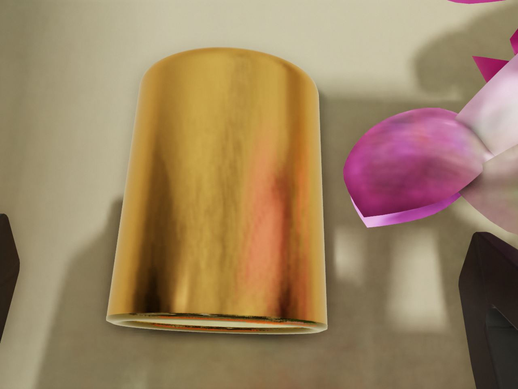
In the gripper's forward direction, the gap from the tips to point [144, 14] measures 9.3 centimeters.
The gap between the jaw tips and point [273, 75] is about 4.3 centimeters.
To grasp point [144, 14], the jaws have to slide left.
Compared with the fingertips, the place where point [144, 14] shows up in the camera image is higher.
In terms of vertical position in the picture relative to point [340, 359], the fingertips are further up.
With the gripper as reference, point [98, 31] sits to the left.
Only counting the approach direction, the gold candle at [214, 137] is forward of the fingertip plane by 2.2 centimeters.
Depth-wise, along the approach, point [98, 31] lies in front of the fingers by 8.6 centimeters.
